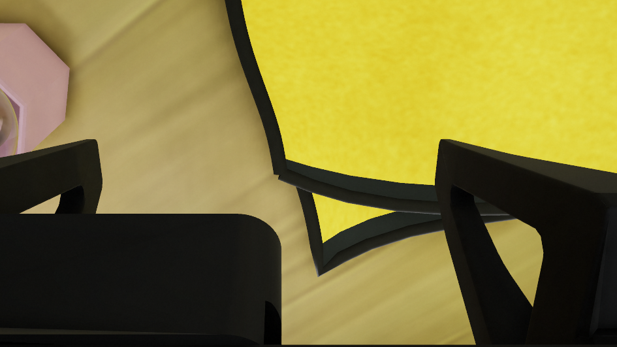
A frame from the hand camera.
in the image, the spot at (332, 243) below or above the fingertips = below
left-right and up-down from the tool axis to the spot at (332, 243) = 2.3 centimetres right, 7.1 centimetres down
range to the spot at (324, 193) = 22.8 centimetres
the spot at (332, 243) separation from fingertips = 9.5 centimetres
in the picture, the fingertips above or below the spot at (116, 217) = above
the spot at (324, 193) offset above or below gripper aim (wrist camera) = 4.2 centimetres down
